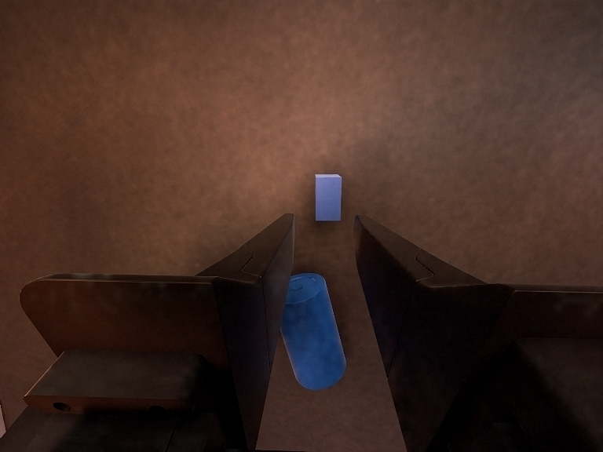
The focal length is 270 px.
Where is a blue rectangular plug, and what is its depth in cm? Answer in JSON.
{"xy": [326, 207], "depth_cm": 12.9}
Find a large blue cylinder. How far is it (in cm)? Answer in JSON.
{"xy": [310, 344], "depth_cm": 14.2}
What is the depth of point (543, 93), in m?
0.137
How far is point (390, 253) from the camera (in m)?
0.072
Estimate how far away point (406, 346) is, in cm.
6.4
